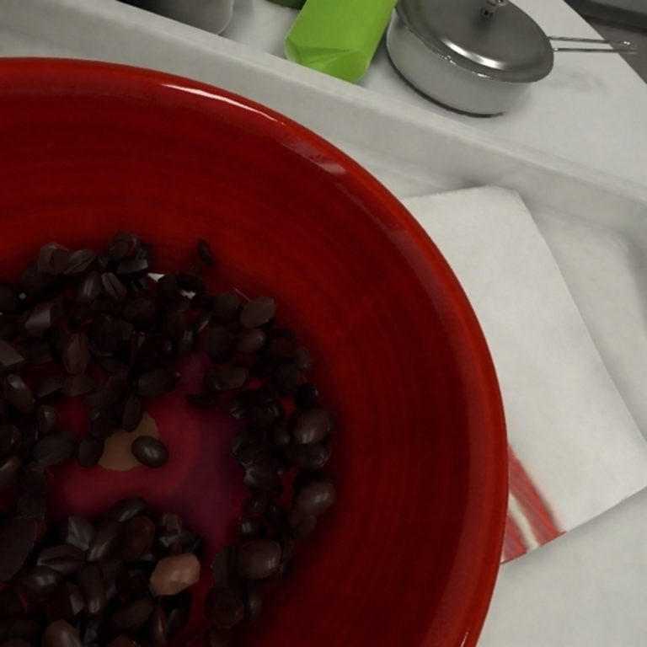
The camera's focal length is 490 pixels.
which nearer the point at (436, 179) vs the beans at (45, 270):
The beans at (45, 270).
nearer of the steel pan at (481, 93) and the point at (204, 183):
The point at (204, 183).
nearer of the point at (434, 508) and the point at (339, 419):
The point at (434, 508).
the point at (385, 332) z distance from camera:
13 cm.
